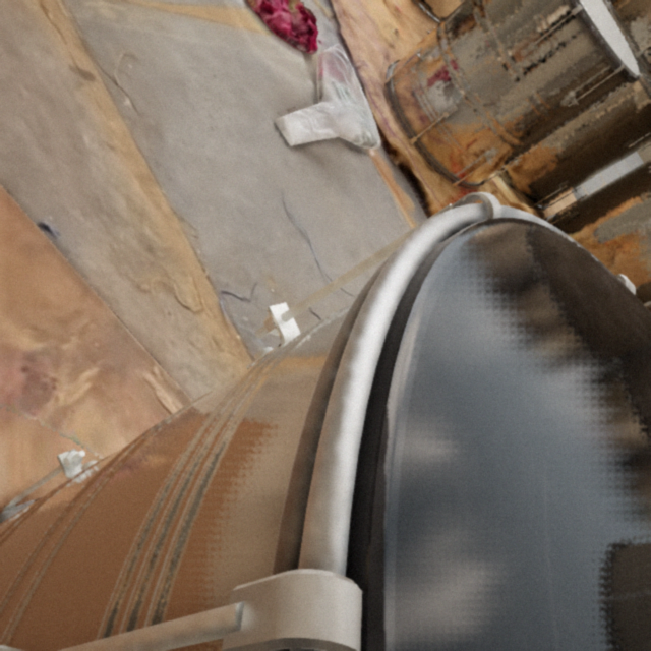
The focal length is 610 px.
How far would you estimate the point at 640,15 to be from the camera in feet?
5.190

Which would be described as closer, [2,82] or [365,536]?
[365,536]

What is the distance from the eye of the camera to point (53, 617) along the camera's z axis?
0.577 ft

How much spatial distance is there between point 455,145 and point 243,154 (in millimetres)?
686

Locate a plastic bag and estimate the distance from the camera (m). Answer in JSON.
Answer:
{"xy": [345, 109], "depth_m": 1.196}

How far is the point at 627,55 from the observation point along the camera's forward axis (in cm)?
136.7

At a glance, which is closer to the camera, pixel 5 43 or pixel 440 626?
pixel 440 626

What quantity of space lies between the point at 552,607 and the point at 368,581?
56 mm

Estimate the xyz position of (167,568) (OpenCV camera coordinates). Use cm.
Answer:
(-3.7, 5.6, 14.1)

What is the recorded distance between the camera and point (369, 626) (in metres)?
0.090

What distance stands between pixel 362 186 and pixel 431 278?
1.078 m

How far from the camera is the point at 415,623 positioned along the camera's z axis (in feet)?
0.315

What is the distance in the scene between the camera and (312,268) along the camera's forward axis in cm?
95.1

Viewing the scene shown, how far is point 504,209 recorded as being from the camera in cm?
23.5

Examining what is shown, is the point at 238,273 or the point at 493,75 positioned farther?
the point at 493,75

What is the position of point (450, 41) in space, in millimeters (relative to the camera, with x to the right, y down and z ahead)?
(285, -650, 1389)

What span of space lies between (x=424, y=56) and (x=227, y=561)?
4.945ft

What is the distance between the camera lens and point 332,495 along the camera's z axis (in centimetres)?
10.0
